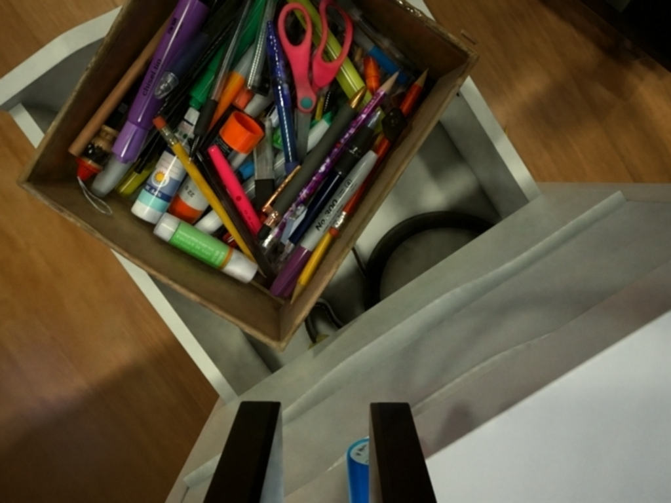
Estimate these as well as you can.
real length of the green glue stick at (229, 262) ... 5.6 cm
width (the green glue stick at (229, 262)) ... 2.0 cm
